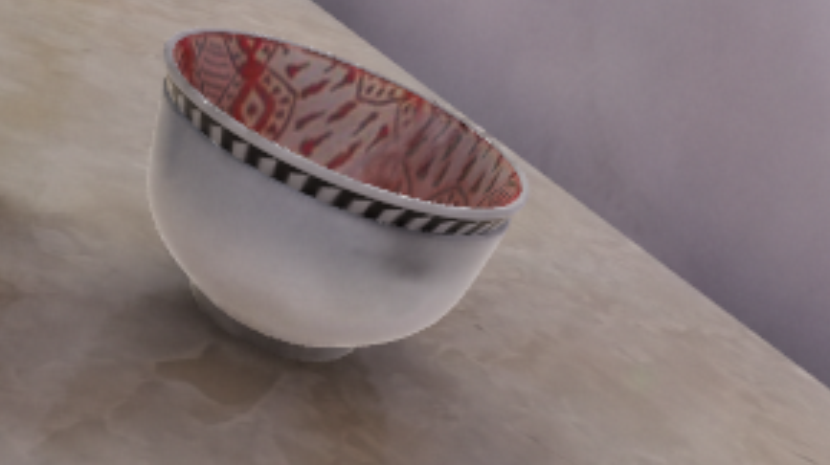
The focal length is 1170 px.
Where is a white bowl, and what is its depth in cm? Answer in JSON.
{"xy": [282, 265], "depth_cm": 33.1}
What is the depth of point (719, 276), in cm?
66.7
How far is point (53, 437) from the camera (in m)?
0.295
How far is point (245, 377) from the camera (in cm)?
35.6
